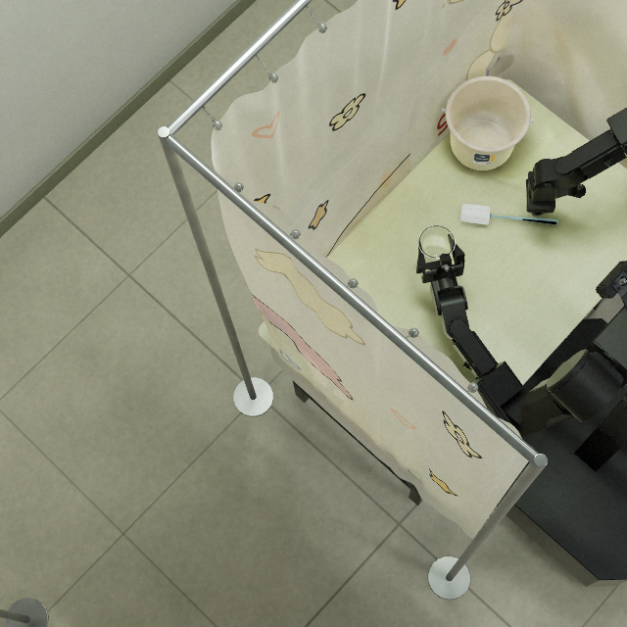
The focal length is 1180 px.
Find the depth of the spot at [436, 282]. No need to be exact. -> The camera is separated from the spot at [436, 282] by 2.9 m.
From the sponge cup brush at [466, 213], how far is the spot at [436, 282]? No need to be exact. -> The segment joining the sponge cup brush at [466, 213] and the spot at [436, 282] has a length of 0.3 m.
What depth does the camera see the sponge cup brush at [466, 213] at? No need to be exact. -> The depth of the sponge cup brush at [466, 213] is 3.1 m.
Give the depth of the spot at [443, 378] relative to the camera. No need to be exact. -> In camera coordinates, the spot at [443, 378] has a depth of 1.8 m.
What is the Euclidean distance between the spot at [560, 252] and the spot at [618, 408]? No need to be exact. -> A string stretched from the spot at [560, 252] to the spot at [618, 408] would measure 0.5 m.
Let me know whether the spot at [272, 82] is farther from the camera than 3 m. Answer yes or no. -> no
